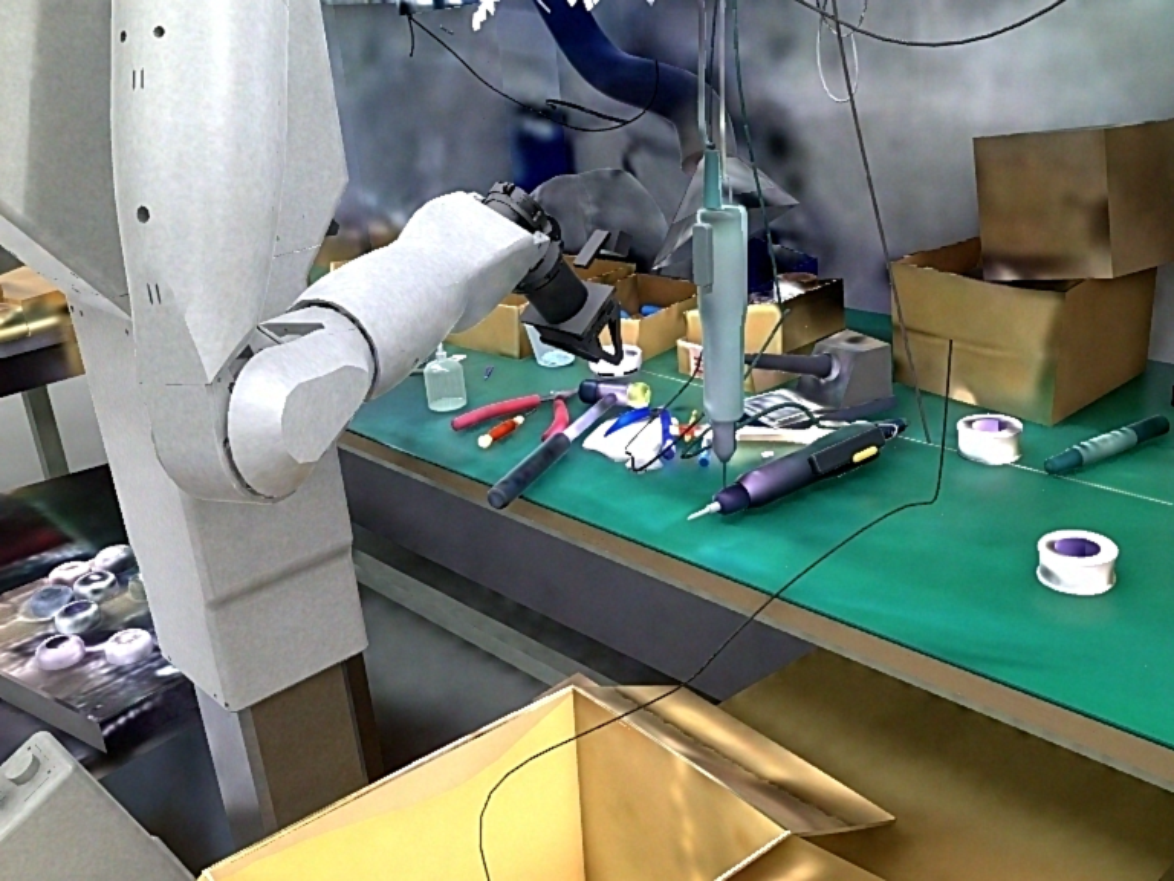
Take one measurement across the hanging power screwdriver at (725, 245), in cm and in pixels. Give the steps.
True span ≈ 4.5 cm
Edges: (692, 245), (747, 245)
Span in the image = 747 - 692 = 55 px
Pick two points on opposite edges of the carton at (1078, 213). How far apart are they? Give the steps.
True span ≈ 14.8 cm
Edges: (1072, 128), (1084, 278)
Span in the image = √((1084 - 1072)² + (278 - 128)²) = 150 px
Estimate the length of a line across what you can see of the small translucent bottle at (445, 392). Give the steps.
True span ≈ 5.9 cm
Edges: (441, 360), (448, 411)
Span in the image = √((448 - 441)² + (411 - 360)²) = 51 px
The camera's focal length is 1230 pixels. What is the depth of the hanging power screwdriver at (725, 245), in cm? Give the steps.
Distance from the camera = focal length · true span / span in the image = 1230 · 4.5 / 55 = 100.6 cm
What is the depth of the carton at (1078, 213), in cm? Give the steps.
Distance from the camera = focal length · true span / span in the image = 1230 · 14.8 / 150 = 121.4 cm
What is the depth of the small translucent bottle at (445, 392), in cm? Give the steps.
Distance from the camera = focal length · true span / span in the image = 1230 · 5.9 / 51 = 142.3 cm
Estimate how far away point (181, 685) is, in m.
1.75
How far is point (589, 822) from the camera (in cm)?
123.2
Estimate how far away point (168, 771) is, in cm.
171.7
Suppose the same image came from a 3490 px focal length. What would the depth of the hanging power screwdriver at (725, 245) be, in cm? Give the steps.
Distance from the camera = focal length · true span / span in the image = 3490 · 4.5 / 55 = 285.5 cm
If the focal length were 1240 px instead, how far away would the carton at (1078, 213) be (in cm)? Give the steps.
Distance from the camera = focal length · true span / span in the image = 1240 · 14.8 / 150 = 122.3 cm
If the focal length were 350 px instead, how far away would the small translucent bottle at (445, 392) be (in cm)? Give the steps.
Distance from the camera = focal length · true span / span in the image = 350 · 5.9 / 51 = 40.5 cm
